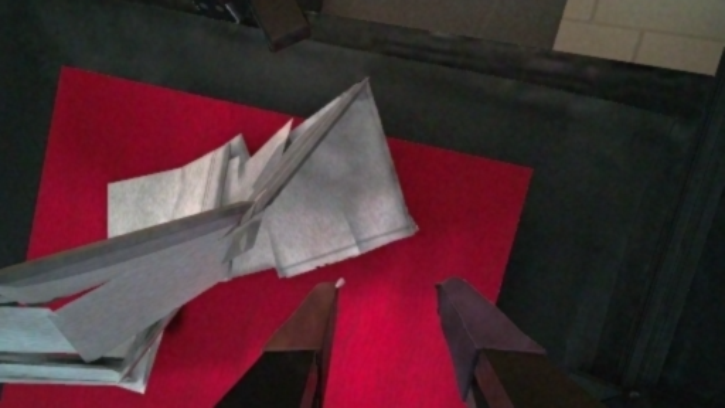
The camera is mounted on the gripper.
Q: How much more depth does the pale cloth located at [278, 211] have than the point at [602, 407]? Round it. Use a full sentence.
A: Seen from the camera, the pale cloth located at [278, 211] lies further off than the point at [602, 407] by about 21 cm.
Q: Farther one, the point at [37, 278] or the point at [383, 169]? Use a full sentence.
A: Of the point at [37, 278] and the point at [383, 169], the more remote from the camera is the point at [383, 169].
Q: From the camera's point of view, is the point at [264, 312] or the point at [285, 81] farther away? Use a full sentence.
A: Of the point at [285, 81] and the point at [264, 312], the one with the larger depth is the point at [285, 81].
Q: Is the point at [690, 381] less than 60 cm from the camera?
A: yes
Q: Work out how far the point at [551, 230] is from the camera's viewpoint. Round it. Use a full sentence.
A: The point at [551, 230] lies at roughly 34 cm from the camera.
